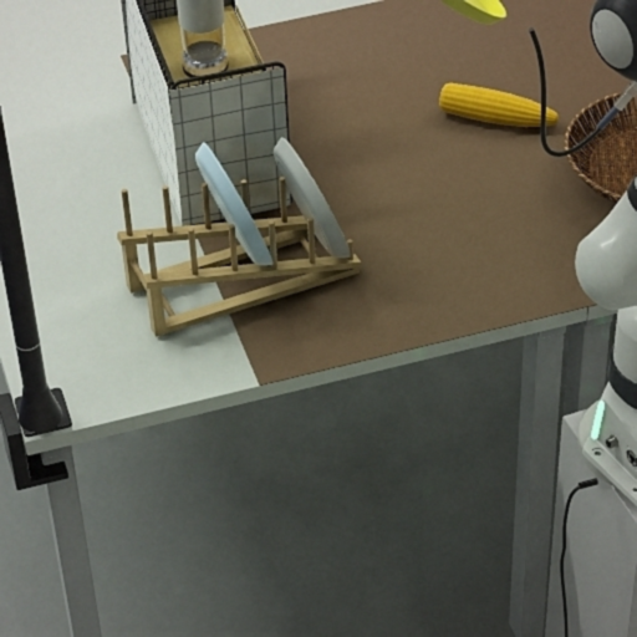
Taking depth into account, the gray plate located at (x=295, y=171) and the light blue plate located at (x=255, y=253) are 0.12 meters apart.
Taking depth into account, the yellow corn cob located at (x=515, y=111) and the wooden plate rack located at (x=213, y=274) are 0.59 meters apart.
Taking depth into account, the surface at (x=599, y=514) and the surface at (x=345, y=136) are 0.71 meters apart.
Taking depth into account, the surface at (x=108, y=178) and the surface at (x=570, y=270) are 0.70 meters apart.
